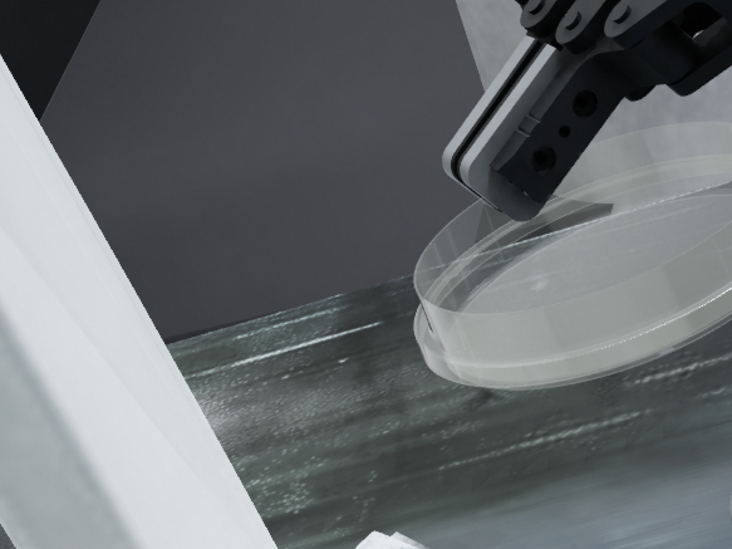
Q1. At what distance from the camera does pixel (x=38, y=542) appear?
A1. 0.45 meters

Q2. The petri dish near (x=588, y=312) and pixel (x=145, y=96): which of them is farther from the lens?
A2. pixel (x=145, y=96)

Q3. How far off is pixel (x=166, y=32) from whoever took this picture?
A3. 1.84 meters

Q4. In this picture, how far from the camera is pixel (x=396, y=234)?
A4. 1.46 meters

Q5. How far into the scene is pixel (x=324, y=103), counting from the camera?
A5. 1.64 meters

